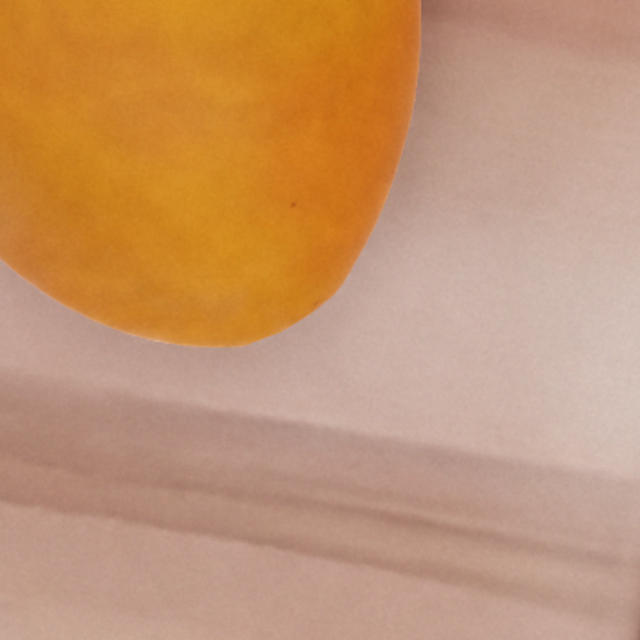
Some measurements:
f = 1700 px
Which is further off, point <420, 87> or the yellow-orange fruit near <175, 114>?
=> point <420, 87>
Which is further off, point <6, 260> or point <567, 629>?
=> point <567, 629>
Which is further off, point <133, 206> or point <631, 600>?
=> point <631, 600>
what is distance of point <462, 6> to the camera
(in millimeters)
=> about 210 millimetres
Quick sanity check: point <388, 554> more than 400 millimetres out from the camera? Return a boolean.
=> false
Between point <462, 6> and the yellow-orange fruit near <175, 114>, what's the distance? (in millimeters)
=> about 61 millimetres
